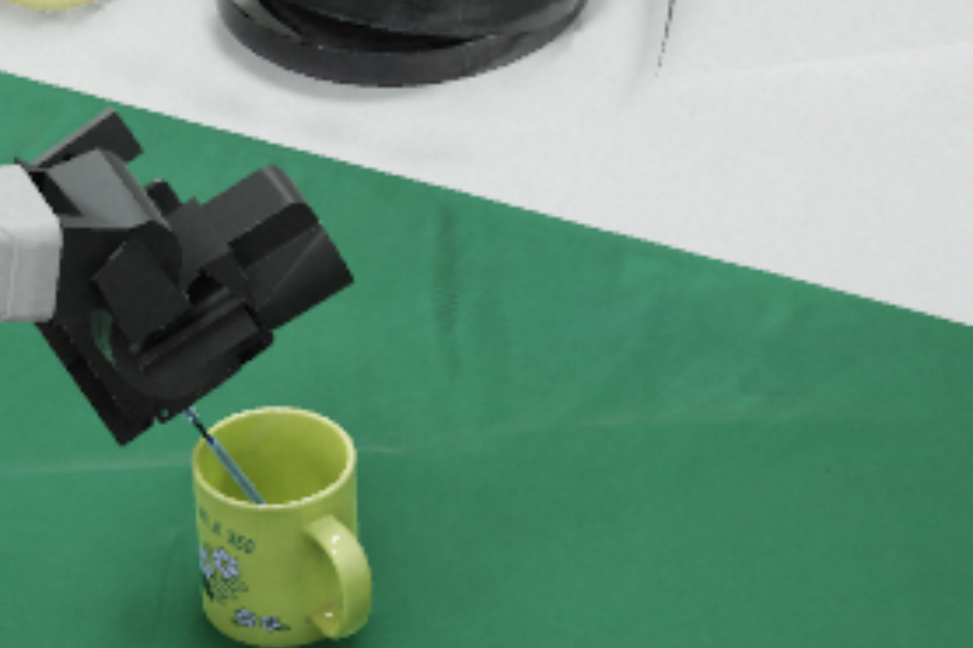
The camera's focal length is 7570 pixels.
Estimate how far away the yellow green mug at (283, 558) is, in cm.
399.1
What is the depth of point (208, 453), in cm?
397.4
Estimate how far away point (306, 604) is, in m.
3.96
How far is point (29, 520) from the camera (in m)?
4.07
